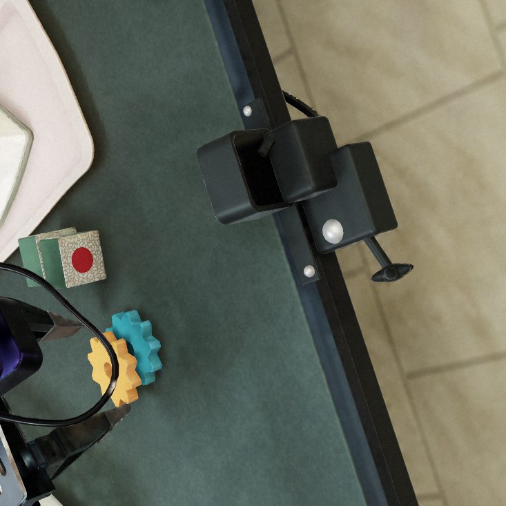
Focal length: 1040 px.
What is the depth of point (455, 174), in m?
1.388
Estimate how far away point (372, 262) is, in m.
1.519
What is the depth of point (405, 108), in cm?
142.8
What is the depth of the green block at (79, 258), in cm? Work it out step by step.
Actual span ≈ 4.2 cm
Edges: (43, 265), (102, 254)
Span in pixels = √((102 − 43)² + (265 − 254)²) = 60 px
Depth = focal length × actual span / span in pixels = 1040 × 4.2 / 60 = 72.8 cm
